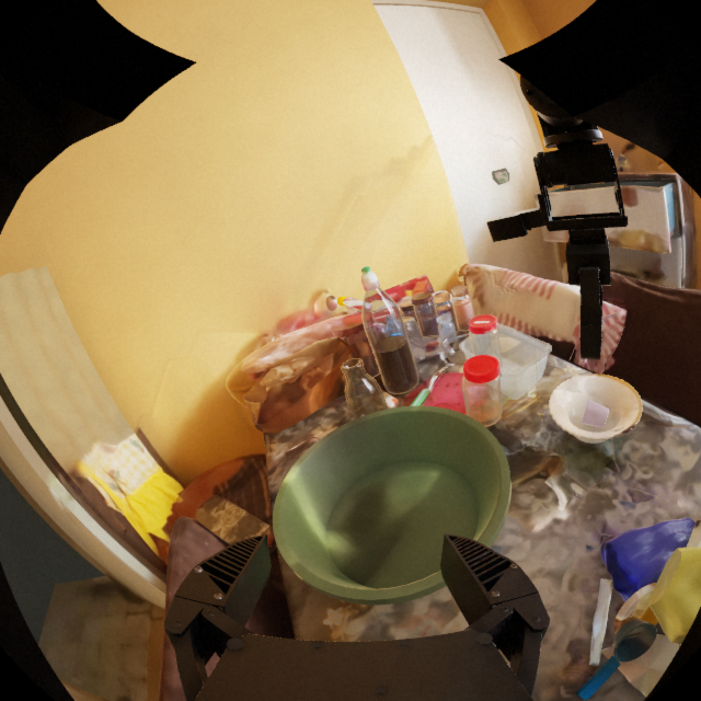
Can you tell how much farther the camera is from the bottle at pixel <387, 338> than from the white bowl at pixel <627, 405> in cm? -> roughly 25.5 cm
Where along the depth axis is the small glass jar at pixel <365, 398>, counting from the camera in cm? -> roughly 53.7 cm
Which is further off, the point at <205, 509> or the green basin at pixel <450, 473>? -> the point at <205, 509>
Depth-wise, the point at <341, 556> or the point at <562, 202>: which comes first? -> the point at <341, 556>
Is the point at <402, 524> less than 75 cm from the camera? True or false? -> true
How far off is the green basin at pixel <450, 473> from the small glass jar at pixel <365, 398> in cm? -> roughly 19.4 cm
